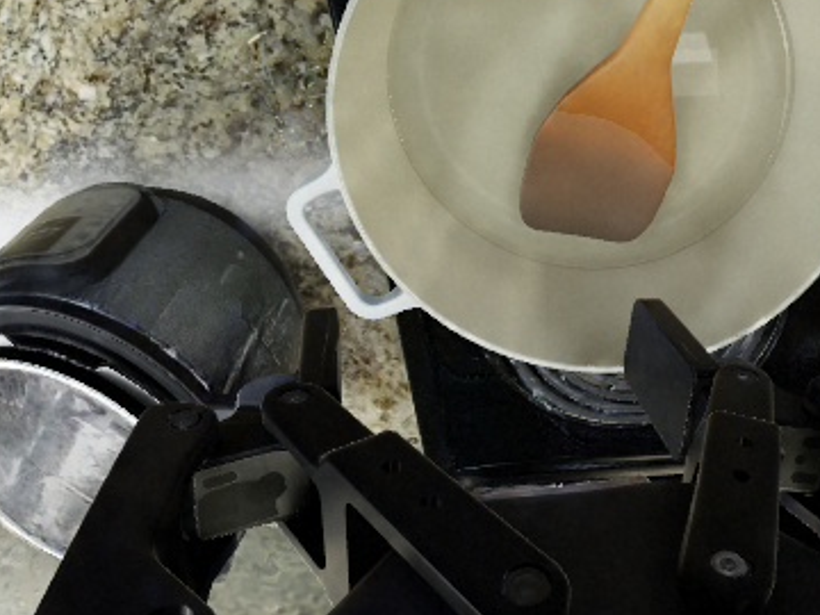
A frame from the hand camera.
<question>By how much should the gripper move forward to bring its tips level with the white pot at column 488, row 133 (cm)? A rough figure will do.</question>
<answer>22 cm</answer>
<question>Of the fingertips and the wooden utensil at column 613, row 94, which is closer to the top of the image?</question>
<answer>the wooden utensil at column 613, row 94</answer>
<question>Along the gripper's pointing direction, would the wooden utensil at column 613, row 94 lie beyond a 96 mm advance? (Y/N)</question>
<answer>Y</answer>
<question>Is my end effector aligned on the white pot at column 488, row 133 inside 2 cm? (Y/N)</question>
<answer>N</answer>
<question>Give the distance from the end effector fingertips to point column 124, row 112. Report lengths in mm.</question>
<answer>417 mm</answer>
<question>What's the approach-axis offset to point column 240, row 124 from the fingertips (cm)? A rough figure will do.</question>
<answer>35 cm</answer>
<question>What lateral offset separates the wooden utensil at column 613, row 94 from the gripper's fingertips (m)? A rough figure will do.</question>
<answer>0.10 m right</answer>
